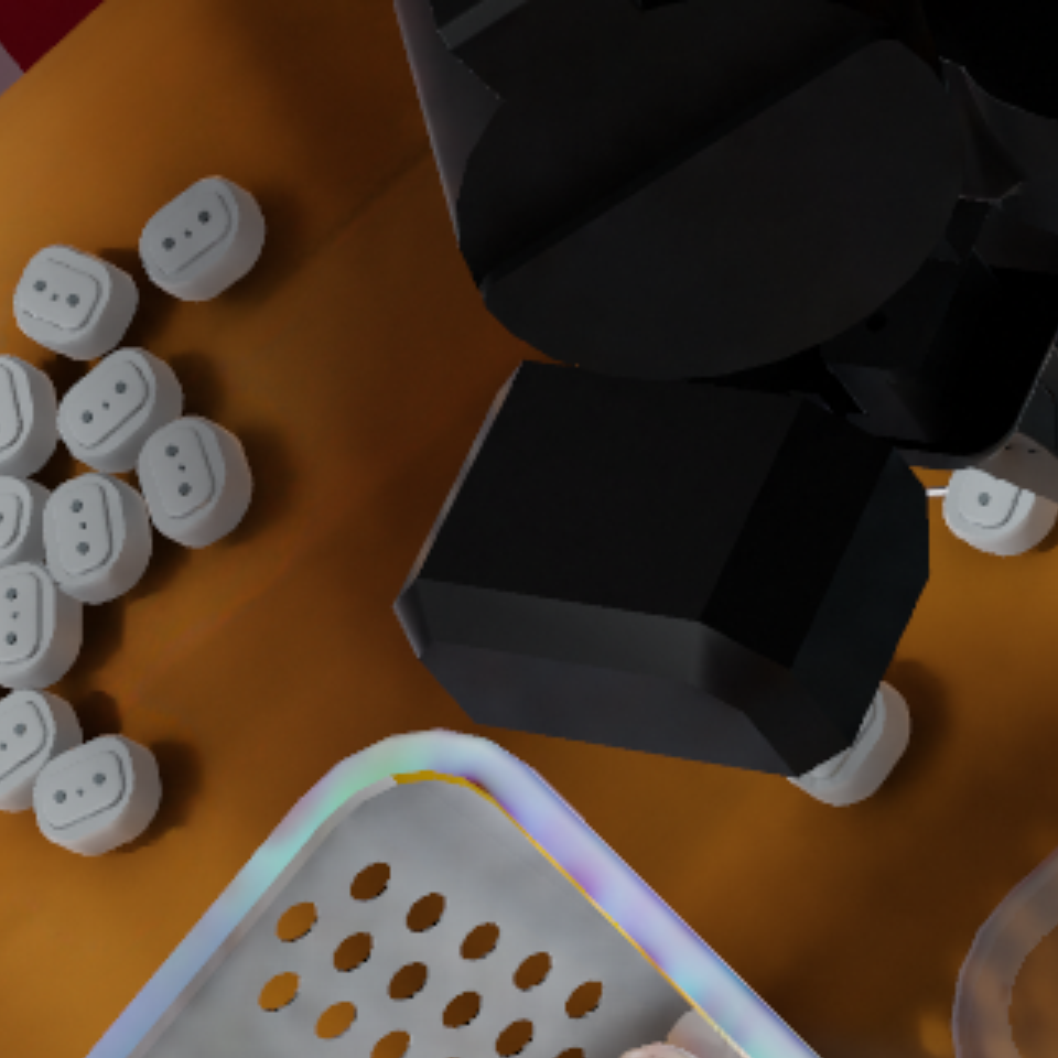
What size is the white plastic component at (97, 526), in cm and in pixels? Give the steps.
True span ≈ 2.4 cm
Endpoints: (97, 473), (97, 605)
Span in pixels = 605 - 473 = 132 px
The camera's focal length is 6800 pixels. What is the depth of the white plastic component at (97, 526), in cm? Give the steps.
Depth = focal length * true span / span in pixels = 6800 * 2.4 / 132 = 123.6 cm
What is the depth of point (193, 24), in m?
1.259
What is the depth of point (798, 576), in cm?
83.9
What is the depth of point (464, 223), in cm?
74.6
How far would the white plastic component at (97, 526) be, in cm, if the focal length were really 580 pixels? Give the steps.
Depth = focal length * true span / span in pixels = 580 * 2.4 / 132 = 10.5 cm
